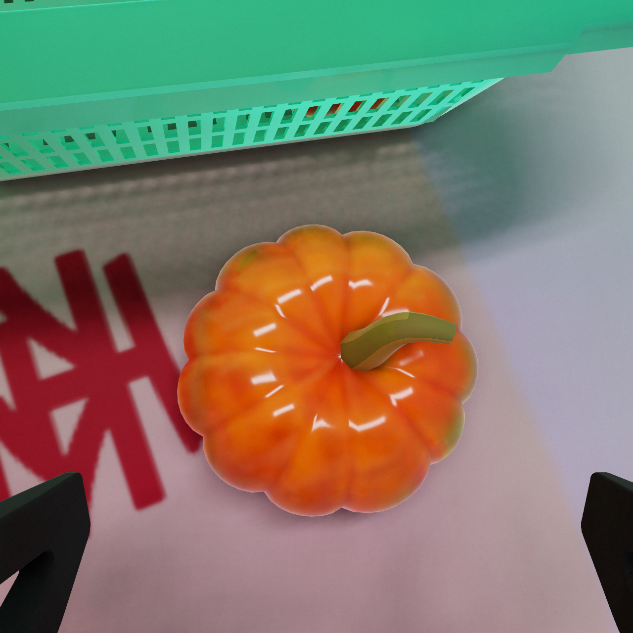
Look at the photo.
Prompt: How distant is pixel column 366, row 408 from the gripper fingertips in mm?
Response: Around 35 mm to pixel column 366, row 408.

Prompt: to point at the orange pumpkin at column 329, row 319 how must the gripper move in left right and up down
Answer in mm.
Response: Move 0 mm left and 20 mm up to align with the orange pumpkin at column 329, row 319.

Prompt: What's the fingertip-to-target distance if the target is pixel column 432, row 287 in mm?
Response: 69 mm.

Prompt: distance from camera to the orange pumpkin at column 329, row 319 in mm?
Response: About 147 mm.

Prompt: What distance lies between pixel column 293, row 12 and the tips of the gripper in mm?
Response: Something like 93 mm.

